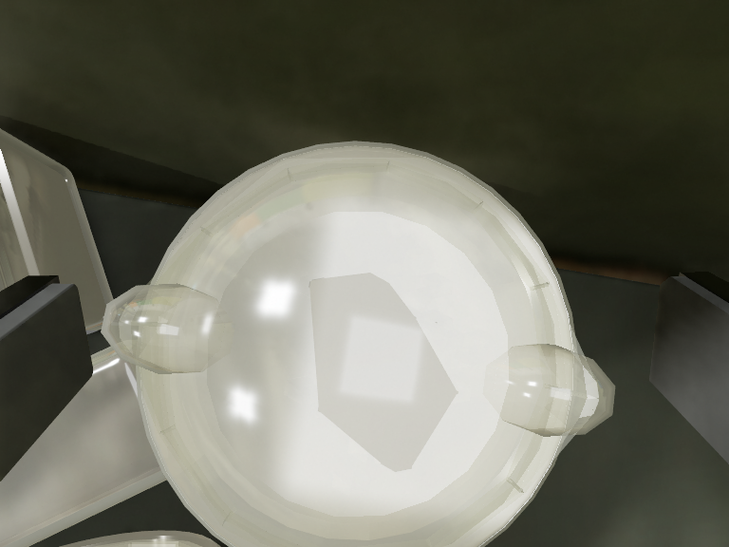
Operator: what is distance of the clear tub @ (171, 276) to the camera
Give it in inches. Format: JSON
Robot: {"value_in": 2.8}
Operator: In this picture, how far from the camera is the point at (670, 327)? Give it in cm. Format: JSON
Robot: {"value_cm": 7.4}
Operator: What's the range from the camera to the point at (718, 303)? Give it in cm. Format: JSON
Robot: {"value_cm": 6.5}
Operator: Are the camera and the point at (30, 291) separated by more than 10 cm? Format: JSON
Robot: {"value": false}
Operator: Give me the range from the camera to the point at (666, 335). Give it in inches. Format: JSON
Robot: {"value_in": 2.9}
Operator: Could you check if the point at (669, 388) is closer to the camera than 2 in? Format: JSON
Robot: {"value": false}
